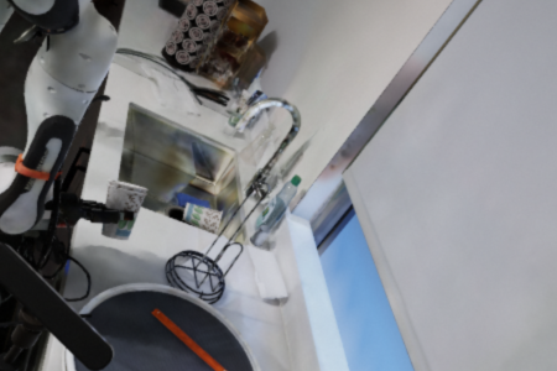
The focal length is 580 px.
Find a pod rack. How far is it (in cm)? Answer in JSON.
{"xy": [207, 12], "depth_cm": 234.1}
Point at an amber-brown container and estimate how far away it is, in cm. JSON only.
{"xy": [239, 32], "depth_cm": 259.2}
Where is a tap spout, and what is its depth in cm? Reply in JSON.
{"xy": [292, 134], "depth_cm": 187.9}
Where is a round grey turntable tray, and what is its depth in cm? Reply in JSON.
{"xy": [149, 367], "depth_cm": 120.9}
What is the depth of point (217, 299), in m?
1.51
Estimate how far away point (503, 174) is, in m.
1.22
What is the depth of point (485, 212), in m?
1.23
